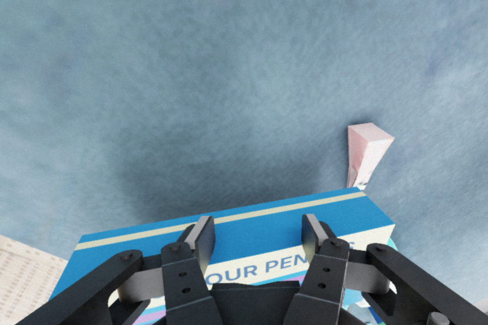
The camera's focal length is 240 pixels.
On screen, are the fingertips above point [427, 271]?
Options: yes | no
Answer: yes
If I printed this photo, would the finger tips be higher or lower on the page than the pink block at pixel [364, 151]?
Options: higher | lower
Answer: lower
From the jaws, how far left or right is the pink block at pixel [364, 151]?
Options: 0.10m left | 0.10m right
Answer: 0.10m right
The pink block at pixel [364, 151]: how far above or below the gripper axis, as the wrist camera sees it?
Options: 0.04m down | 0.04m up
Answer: 0.04m up
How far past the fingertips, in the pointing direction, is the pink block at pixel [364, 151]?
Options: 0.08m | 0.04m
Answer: 0.08m
